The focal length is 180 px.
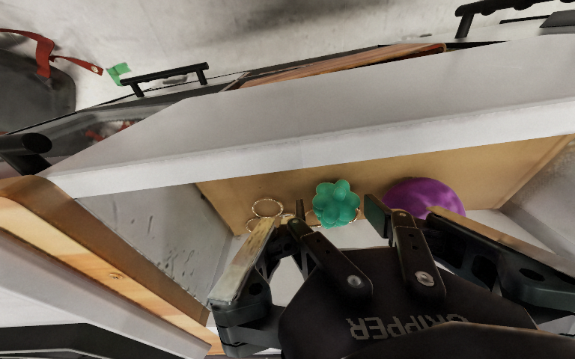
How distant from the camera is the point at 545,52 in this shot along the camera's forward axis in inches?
4.27

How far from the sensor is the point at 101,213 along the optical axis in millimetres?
89

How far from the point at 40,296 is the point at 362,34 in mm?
681

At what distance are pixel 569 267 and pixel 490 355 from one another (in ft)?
0.254

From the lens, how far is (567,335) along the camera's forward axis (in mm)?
63

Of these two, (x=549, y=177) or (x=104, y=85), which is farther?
(x=104, y=85)

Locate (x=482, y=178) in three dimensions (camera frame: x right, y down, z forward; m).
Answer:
(0.194, -0.001, 0.175)

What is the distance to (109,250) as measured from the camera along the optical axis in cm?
9.2

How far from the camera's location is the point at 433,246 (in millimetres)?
108

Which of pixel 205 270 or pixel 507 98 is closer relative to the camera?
pixel 507 98

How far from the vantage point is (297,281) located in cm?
17.8

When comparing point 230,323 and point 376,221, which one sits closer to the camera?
point 230,323

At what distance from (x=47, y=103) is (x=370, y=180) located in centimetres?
86.9

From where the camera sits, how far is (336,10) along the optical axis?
0.452 meters

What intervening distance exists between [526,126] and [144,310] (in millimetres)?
227

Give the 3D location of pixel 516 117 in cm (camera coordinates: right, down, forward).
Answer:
(7.6, -2.1, 5.8)

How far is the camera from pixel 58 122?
1.013 feet
